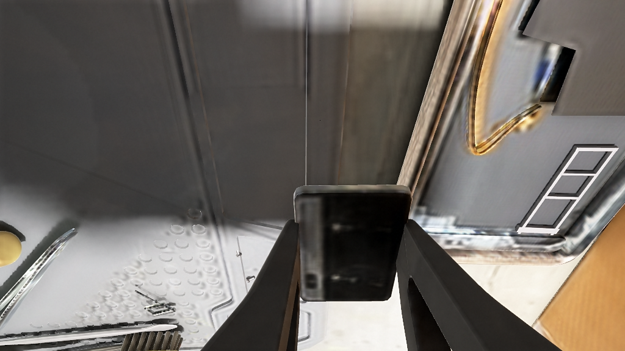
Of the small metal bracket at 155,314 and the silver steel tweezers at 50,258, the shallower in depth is the silver steel tweezers.
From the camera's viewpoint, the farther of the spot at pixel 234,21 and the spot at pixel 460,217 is the spot at pixel 460,217.
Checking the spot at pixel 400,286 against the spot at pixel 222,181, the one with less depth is the spot at pixel 400,286.
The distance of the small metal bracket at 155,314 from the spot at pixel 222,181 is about 8.7 cm.
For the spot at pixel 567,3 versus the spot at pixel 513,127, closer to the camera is the spot at pixel 567,3.
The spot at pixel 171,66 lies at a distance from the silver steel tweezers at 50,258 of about 8.9 cm.
